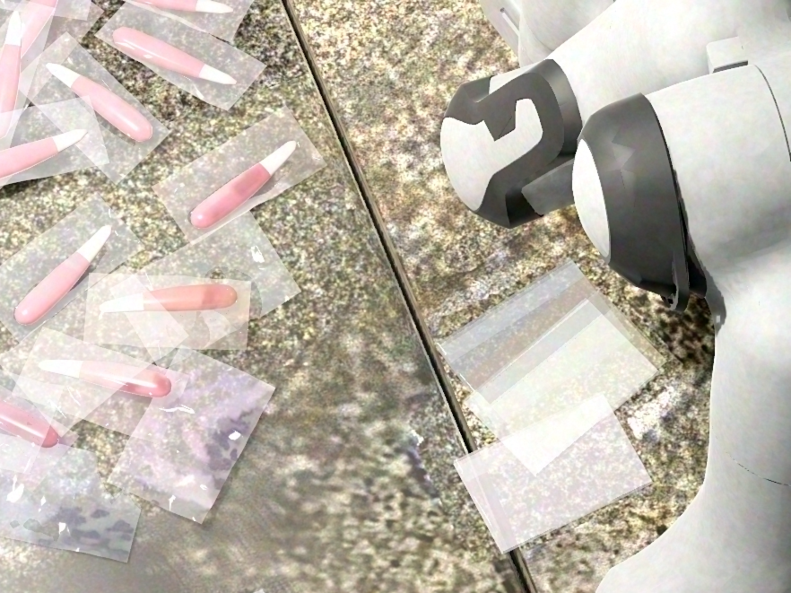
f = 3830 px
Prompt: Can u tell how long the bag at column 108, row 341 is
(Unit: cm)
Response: It comes to about 11 cm.

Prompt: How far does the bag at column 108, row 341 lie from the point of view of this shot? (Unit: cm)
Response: I'd say 274 cm.

